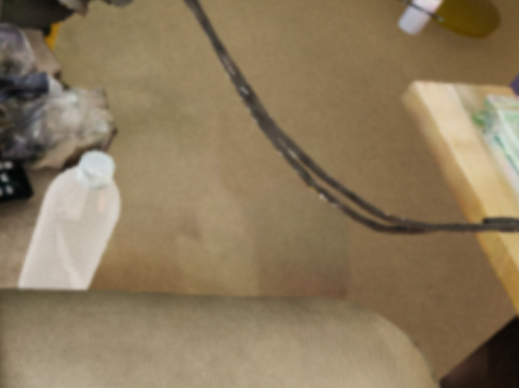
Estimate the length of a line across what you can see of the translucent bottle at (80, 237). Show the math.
True span ≈ 6.2 cm
Edge pixels: (36, 223), (106, 246)
Span in pixels = √((106 − 36)² + (246 − 223)²) = 74 px
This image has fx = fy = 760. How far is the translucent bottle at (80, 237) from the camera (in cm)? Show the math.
Depth = focal length × true span / span in pixels = 760 × 6.2 / 74 = 63.7 cm
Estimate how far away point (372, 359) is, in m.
0.628
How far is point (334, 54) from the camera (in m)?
2.304
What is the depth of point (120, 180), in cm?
170.5
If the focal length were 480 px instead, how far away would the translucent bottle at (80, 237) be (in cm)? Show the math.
Depth = focal length × true span / span in pixels = 480 × 6.2 / 74 = 40.2 cm
